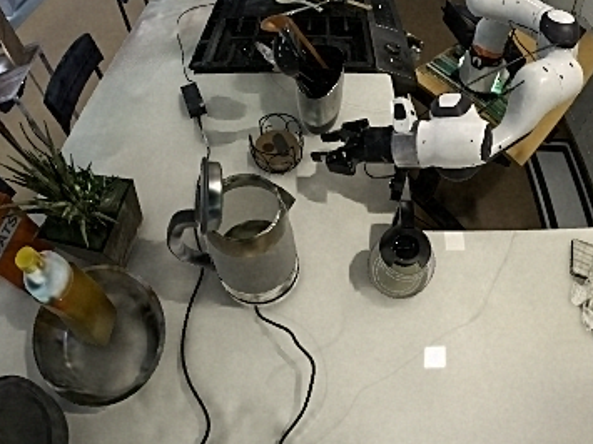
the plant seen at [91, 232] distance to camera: 632 millimetres
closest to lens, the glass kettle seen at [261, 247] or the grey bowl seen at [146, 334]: The glass kettle
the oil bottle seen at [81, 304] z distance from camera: 580 millimetres
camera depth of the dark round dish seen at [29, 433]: 528 millimetres
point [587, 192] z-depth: 1848 millimetres
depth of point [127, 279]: 656 millimetres
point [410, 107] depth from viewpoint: 680 millimetres
